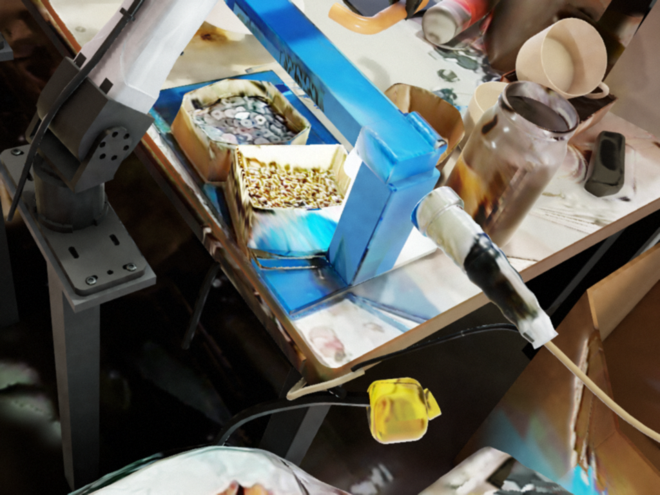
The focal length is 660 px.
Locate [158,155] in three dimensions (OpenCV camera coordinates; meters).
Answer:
(-0.198, -0.106, 0.766)

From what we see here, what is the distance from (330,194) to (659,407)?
1.104 m

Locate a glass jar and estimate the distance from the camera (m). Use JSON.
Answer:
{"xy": [520, 131], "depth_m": 0.674}

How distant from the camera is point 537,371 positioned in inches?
42.15

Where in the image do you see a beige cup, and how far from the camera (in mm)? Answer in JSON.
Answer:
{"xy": [573, 62], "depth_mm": 1005}

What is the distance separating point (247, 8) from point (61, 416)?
650mm

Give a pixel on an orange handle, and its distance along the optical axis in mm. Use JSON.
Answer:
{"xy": [387, 18], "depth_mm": 826}

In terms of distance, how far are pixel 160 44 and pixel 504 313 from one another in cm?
36.4

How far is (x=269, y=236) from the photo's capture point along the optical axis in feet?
2.224

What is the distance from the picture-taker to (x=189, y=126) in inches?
28.73

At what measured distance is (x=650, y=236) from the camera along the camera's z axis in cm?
125.4

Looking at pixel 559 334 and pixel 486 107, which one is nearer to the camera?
pixel 486 107

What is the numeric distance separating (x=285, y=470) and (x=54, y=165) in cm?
40.4

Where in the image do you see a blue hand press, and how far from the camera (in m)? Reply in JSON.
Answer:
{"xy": [397, 148], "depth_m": 0.579}

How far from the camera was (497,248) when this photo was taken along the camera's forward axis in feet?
1.796

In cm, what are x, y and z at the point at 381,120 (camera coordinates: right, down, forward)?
(4.7, -11.5, 60.1)

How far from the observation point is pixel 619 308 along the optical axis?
1.250 metres

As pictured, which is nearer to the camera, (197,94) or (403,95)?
(197,94)

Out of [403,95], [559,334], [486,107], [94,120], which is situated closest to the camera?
[94,120]

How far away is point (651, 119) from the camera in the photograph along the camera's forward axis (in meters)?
1.064

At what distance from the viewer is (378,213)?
60.8 cm
